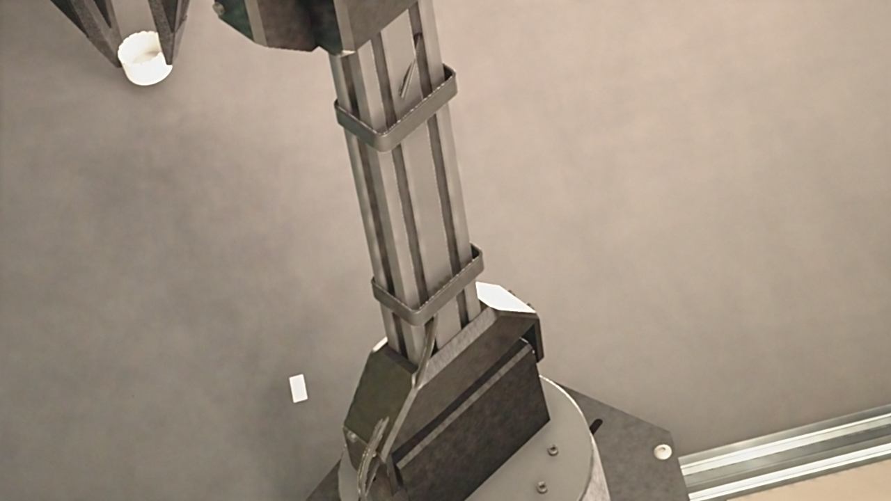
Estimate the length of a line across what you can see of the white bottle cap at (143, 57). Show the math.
Physical span ≈ 3.5 cm
Edges: (133, 34), (154, 82)
Span in the image = sqrt((154 - 133)^2 + (82 - 34)^2) = 52 px
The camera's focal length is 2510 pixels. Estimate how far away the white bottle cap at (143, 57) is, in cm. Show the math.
Distance = focal length * physical span / span in the image = 2510 * 3.5 / 52 = 168.9 cm
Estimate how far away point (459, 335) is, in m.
1.104
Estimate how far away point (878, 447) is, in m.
1.280
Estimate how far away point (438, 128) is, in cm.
100.5
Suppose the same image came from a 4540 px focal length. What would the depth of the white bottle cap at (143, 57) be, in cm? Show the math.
Distance = focal length * physical span / span in the image = 4540 * 3.5 / 52 = 305.6 cm
